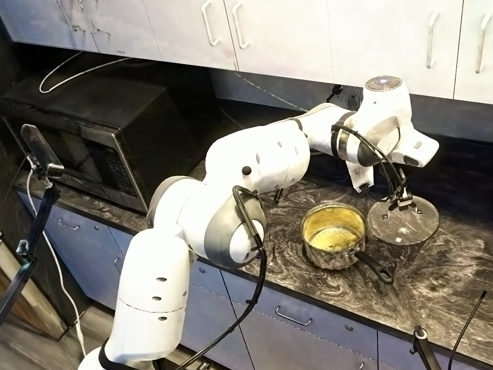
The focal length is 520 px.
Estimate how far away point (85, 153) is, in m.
1.68
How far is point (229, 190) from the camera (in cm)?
79.5
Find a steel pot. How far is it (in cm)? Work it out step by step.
Pixel: (339, 215)
Edges: (315, 263), (365, 240)
Apparent span = sqrt((365 - 315)**2 + (263 - 240)**2) = 55 px
Real span ~ 14.3 cm
Distance from the camera = focal length * real span / apparent span = 520 * 14.3 / 55 = 135.2 cm
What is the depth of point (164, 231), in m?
0.80
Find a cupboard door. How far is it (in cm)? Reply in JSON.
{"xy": [287, 349], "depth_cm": 169.9}
